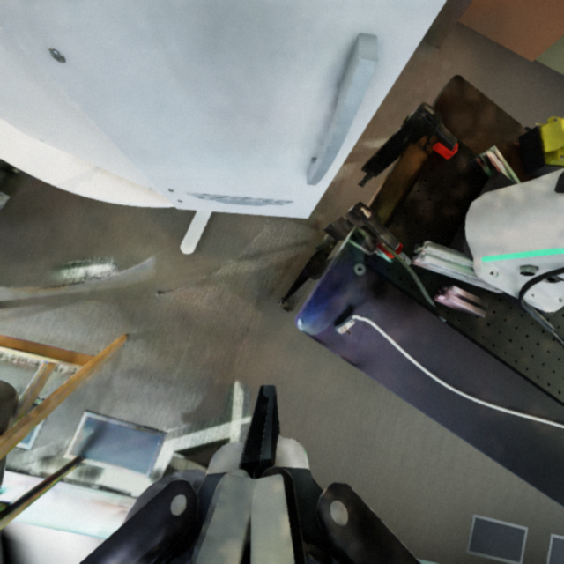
Of the spot at pixel [507, 242] and the spot at pixel [55, 74], which sits deeper in the scene?
The spot at pixel [507, 242]
I want to know how far the spot at pixel [310, 260] is from the camera. [cm]
About 109.5 cm
How far does the spot at pixel [233, 464] lie from the point of view of this shot (cm)?
About 6.7 cm
What's the camera's distance to the spot at pixel [92, 430] (cm)?
About 98.3 cm
